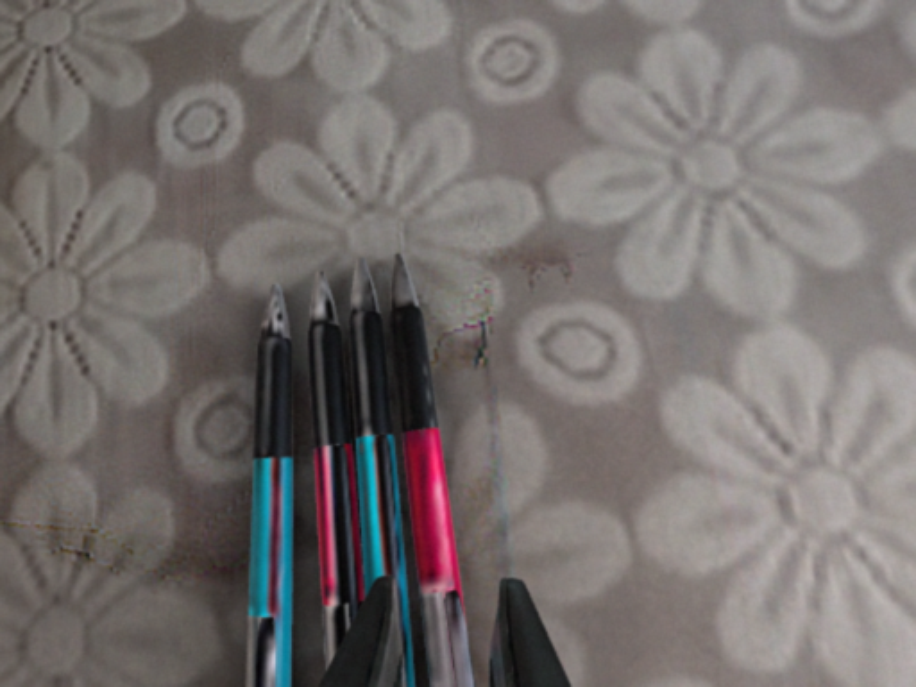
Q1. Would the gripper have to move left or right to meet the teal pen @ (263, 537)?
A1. left

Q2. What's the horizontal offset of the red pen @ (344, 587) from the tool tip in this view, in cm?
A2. 2.5 to the left

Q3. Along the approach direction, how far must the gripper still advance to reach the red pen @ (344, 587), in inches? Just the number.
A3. 1.0

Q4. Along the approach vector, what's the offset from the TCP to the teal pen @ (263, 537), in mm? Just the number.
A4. 35

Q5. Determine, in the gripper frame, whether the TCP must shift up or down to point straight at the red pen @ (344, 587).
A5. down

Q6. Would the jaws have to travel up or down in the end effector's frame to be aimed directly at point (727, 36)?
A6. up

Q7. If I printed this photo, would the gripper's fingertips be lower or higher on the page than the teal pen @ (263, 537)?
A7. lower

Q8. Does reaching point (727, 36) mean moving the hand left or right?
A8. right

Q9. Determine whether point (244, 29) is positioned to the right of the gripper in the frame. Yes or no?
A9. no

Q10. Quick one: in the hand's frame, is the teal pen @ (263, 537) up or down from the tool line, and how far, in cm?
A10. 2.2 down

